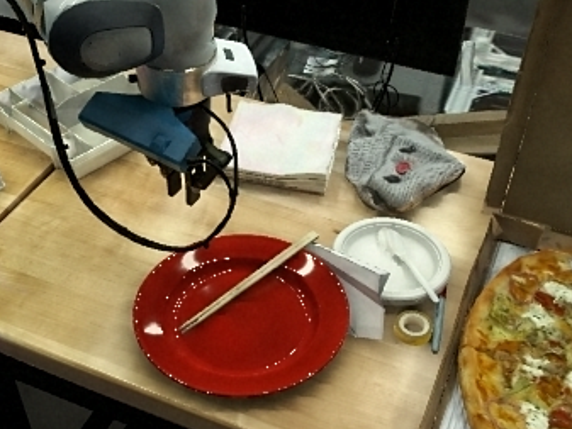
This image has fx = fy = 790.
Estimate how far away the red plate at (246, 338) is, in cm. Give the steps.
Physical size ≈ 25.8 cm
Edges: (132, 316), (349, 316)
Size in the image = 349 − 132 = 217 px
Depth = focal length × physical size / size in the image = 790 × 25.8 / 217 = 93.9 cm
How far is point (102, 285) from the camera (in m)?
1.007
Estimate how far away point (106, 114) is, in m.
0.837
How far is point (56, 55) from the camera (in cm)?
74.6
